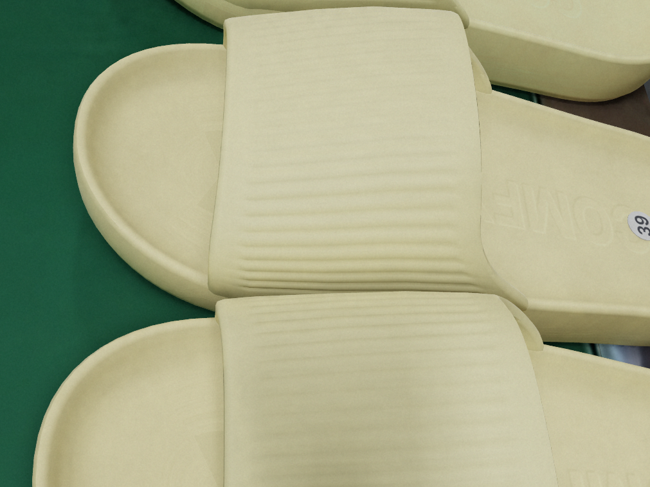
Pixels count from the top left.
[INFO] depth of the point at 172,90: 28 cm.
[INFO] depth of the point at 296,411: 18 cm.
[INFO] depth of the point at 471,83: 23 cm.
[INFO] depth of the point at 81,169: 23 cm.
[INFO] depth of the point at 205,466: 22 cm.
[INFO] depth of the point at 469,393: 18 cm.
[INFO] the point at 416,116 observed depth: 23 cm.
[INFO] Euclidean distance the point at 205,466 to the point at 416,116: 11 cm.
